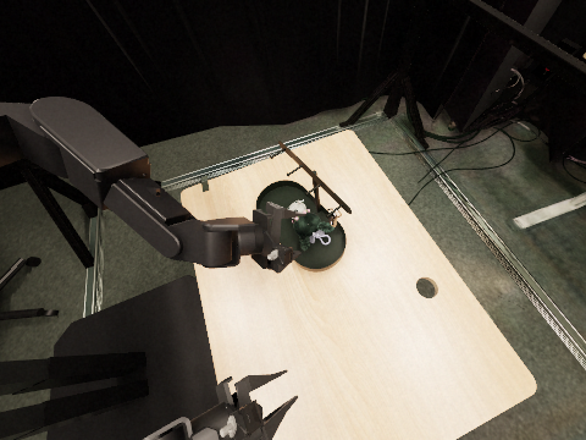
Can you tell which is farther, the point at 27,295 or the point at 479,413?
the point at 27,295

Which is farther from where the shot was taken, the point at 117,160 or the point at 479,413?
the point at 479,413

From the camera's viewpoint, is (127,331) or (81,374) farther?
(127,331)

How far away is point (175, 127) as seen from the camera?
5.675ft

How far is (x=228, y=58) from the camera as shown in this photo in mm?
1399

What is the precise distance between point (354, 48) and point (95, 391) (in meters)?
1.900

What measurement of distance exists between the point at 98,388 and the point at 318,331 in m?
0.910

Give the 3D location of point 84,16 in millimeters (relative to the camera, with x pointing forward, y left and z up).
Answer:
(1172, 962, 946)

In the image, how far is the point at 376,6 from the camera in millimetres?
1287

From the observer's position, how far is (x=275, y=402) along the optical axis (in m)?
0.482

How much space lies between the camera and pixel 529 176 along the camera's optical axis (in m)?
1.320

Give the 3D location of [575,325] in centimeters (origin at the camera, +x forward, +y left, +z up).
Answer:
(97.5, -126.8, -47.4)

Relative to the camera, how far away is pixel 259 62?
1416 millimetres

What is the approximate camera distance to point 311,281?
1.910 feet

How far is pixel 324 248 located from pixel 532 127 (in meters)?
1.874

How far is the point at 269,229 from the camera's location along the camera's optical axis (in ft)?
1.393

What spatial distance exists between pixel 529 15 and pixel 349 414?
5.226 feet
